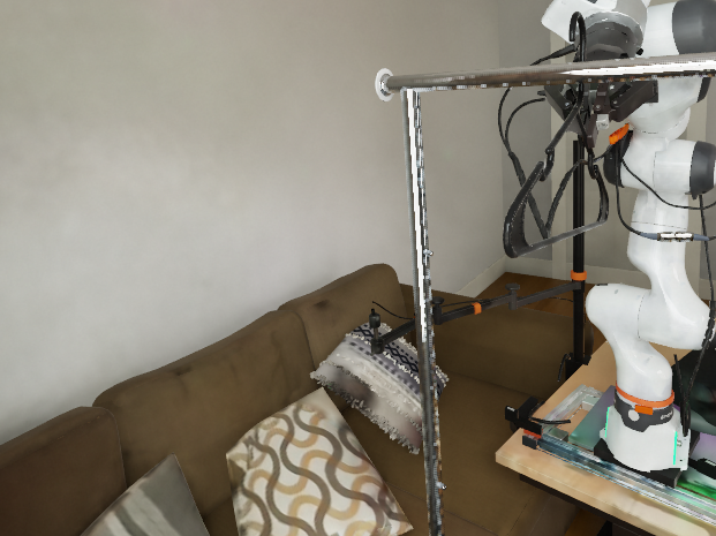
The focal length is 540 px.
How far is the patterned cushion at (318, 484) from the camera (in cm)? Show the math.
Actual size: about 40.0 cm
Endpoints: (238, 531), (368, 456)
Size in pixels = sqrt((368 - 238)^2 + (531 - 456)^2) = 150 px
Depth = focal length * actual size / size in pixels = 540 * 40.0 / 150 = 144.0 cm
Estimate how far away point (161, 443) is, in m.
1.48
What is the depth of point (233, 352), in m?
1.72
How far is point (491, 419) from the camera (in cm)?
192.2
